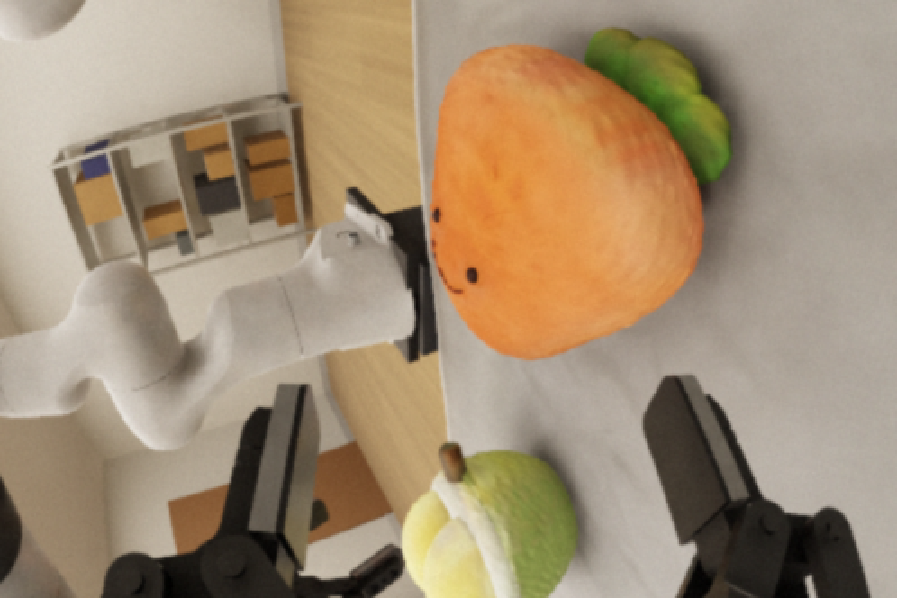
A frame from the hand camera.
The sideways correction needed to align the end effector with the orange carrot plush toy seen at <611, 191> is six centimetres to the right.
In the photo, pixel <816, 152> is found to the right of the gripper.
The remaining forward travel before the fingers are even with the orange carrot plush toy seen at <611, 191> is eight centimetres.
The sideways correction needed to align the end effector with pixel <361, 589> is five centimetres to the left.
